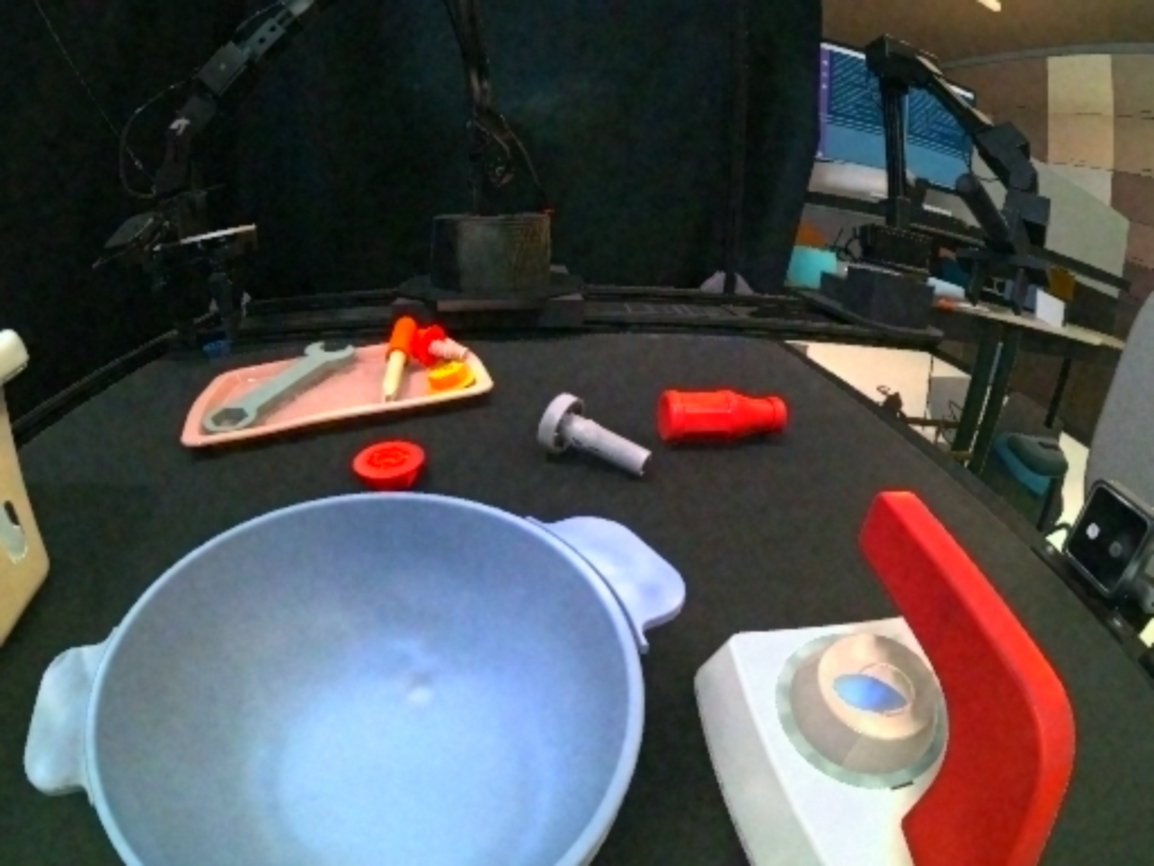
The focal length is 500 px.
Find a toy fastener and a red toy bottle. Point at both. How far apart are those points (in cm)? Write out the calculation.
Toy fastener: pixel (555, 425), depth ≈ 25.1 cm
Red toy bottle: pixel (681, 425), depth ≈ 26.9 cm
Difference across the image ≈ 6.8 cm
Depth difference = 26.9 - 25.1 = 1.8 cm
Straight-line distance = sqrt(difference across the image^2 + depth difference^2) = sqrt(6.8^2 + 1.8^2) = 7.0 cm
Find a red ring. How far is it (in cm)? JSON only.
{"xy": [402, 456], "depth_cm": 23.8}
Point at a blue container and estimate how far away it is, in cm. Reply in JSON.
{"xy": [395, 679], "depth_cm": 13.2}
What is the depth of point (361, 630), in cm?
13.8
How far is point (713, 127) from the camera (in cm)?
59.7
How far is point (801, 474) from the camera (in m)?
0.257
